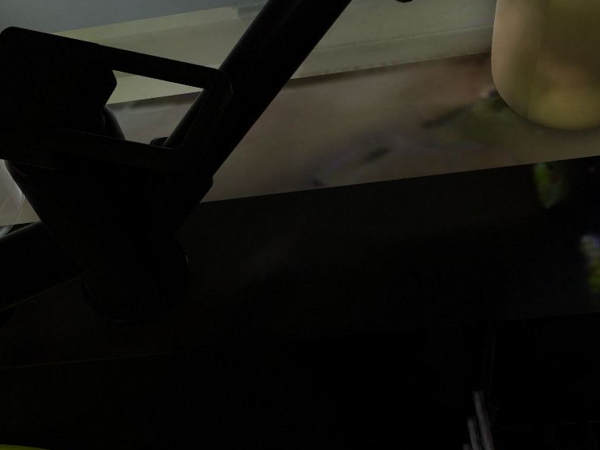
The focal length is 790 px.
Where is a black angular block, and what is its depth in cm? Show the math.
Position in the image: (49, 75)
Endpoints: (74, 166), (100, 44)
Size in the image = √((100 - 74)² + (166 - 44)²) = 125 px
Real size ≈ 4.0 cm
Distance from the camera = focal length · real size / size in the image = 790 · 4.0 / 125 = 25.3 cm
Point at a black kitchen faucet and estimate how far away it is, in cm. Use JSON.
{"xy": [147, 269], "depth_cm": 31.4}
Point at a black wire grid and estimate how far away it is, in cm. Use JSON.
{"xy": [484, 409], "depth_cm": 30.6}
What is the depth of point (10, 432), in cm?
38.8
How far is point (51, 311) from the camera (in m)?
0.346
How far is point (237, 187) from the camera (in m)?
0.369
